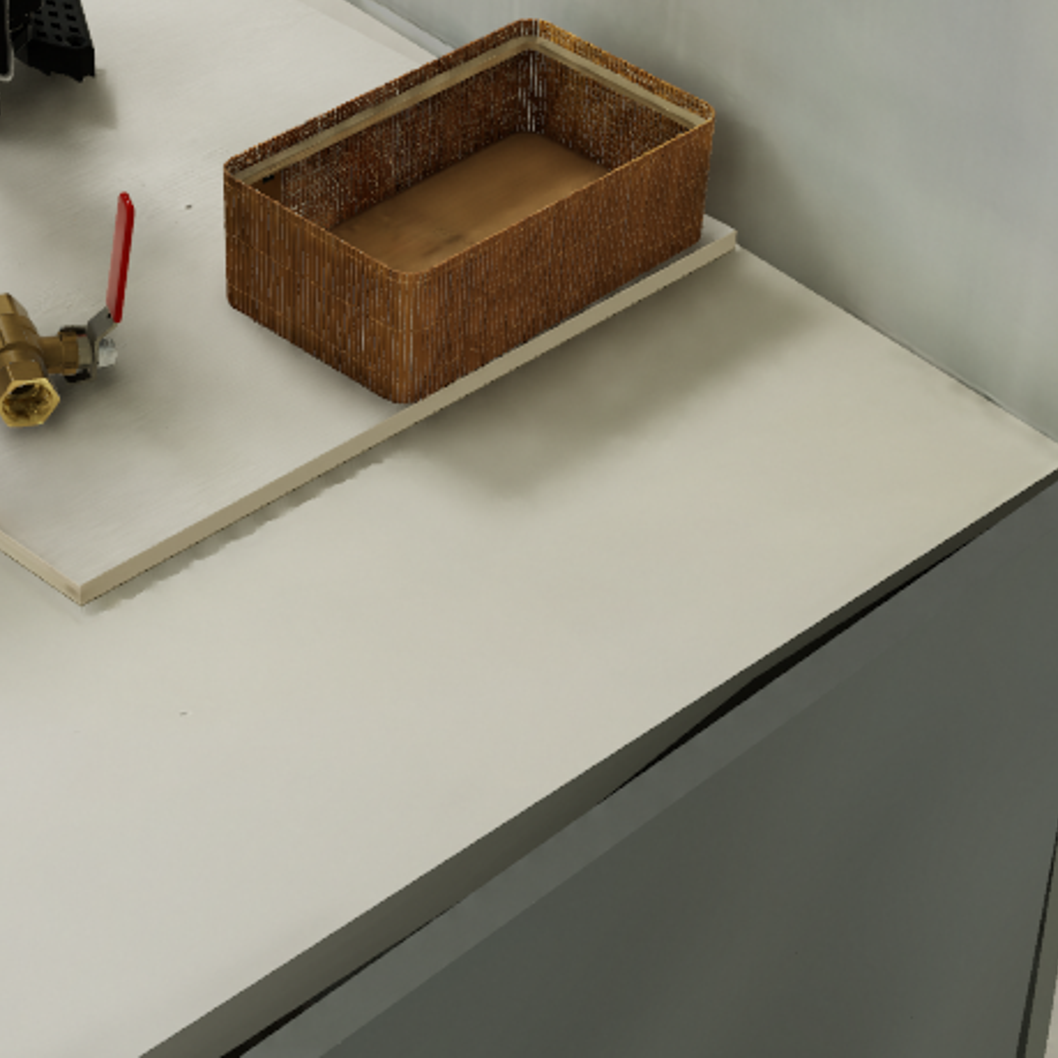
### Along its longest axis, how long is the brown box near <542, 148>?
Looks like 0.23m.

